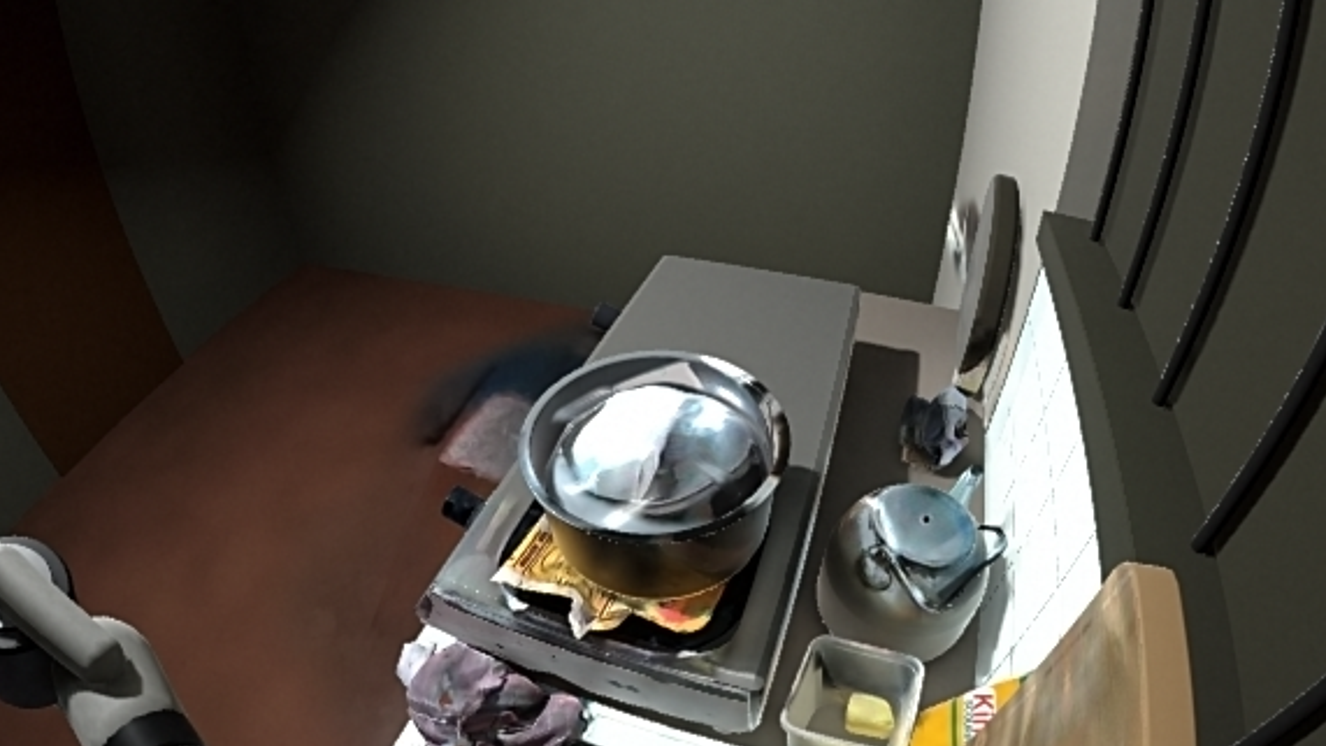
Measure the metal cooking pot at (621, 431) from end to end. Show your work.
True span ≈ 21.5 cm
Opposite edges: (550, 526), (782, 410)
Apparent span = √((782 - 550)² + (526 - 410)²) = 259 px
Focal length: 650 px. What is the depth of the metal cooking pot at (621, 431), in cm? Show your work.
Depth = focal length · true span / apparent span = 650 · 21.5 / 259 = 54.0 cm
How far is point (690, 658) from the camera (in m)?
0.50
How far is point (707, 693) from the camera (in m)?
0.49
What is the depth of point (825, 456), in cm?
68.7
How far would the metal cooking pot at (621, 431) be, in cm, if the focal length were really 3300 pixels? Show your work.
Depth = focal length · true span / apparent span = 3300 · 21.5 / 259 = 273.9 cm
